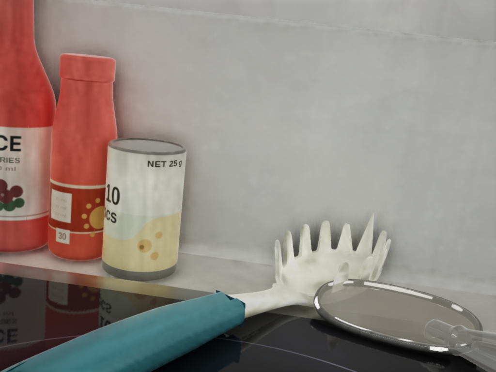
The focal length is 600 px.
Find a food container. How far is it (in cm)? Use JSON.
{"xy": [131, 203], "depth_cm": 21.3}
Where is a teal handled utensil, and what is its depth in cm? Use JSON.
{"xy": [297, 284], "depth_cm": 22.4}
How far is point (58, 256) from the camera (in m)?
0.233
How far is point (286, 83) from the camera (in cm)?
24.1
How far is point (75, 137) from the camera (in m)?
0.220
